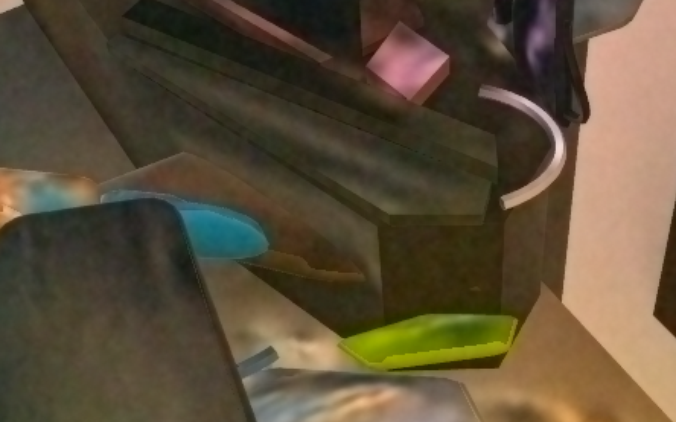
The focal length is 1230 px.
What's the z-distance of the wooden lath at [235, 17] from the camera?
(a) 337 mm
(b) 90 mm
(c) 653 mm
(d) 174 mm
c
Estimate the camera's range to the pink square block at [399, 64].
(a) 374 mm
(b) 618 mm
b
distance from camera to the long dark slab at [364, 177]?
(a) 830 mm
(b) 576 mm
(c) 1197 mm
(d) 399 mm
b
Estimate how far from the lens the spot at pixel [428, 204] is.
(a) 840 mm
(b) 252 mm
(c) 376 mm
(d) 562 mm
d
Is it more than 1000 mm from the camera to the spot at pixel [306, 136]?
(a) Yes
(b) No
b
